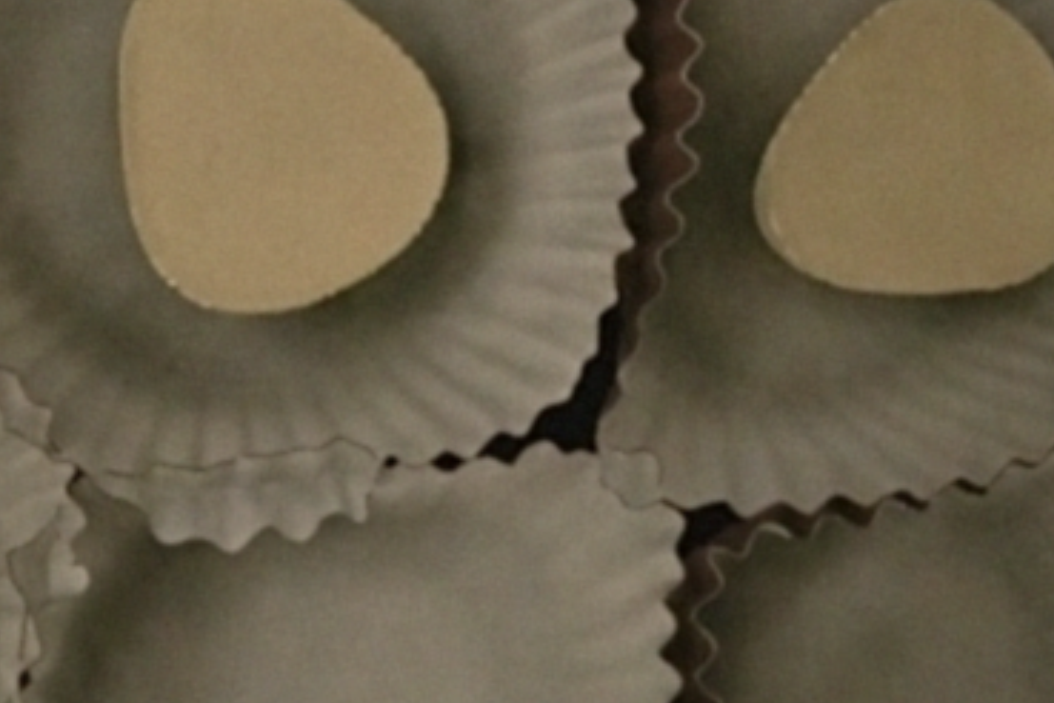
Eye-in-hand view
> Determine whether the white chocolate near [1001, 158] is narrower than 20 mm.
no
